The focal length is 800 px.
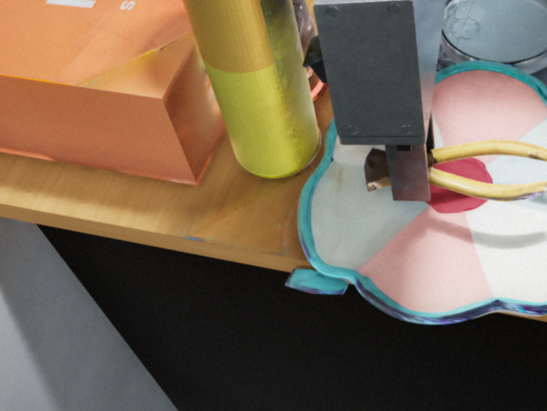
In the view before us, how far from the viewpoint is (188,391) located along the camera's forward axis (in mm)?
994

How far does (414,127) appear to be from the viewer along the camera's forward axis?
385 mm

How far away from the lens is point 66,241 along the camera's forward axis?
28.39 inches

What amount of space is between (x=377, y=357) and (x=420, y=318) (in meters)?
0.245

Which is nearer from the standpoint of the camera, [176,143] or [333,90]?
[333,90]

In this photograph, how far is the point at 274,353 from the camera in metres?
0.793

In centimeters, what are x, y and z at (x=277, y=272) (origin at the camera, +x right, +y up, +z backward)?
(0.3, -5.4, -64.1)

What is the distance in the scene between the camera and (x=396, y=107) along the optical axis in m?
0.379

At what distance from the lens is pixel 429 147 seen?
52.1 centimetres

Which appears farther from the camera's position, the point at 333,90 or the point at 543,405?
the point at 543,405

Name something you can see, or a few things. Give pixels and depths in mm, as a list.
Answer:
- yellow handled pliers (499, 194): 485 mm

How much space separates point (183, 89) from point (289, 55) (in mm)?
79

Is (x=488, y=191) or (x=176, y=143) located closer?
(x=488, y=191)

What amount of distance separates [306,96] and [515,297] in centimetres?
19.2

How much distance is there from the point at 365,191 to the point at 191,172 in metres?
0.129

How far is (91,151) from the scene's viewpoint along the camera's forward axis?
0.607m

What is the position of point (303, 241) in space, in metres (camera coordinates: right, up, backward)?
(0.020, -0.024, -0.539)

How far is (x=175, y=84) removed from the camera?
0.525m
